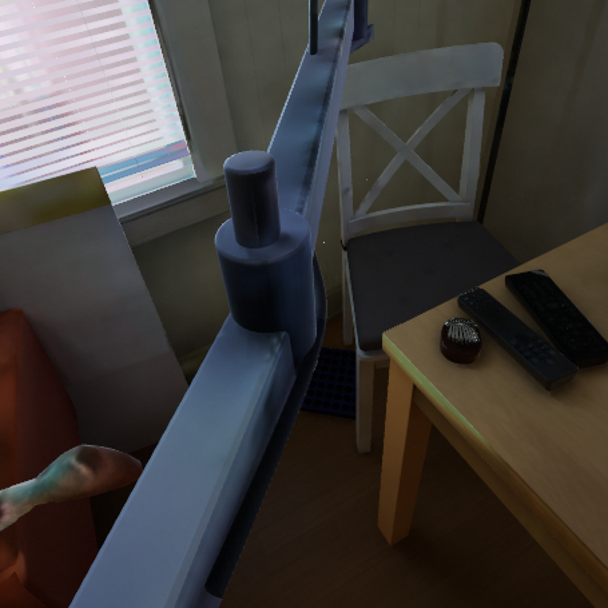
Input: which is nearer, the white chair at column 408, row 271 or the large black remote at column 536, row 295
Output: The large black remote, I think.
Input: I need the actual distance from the small dark gadget at column 454, row 330 to the white chair at column 408, row 271, not the on-screen one.
Output: Around 501 millimetres.
Input: How long is it, the large black remote at column 536, row 295?
Output: close to 158 millimetres
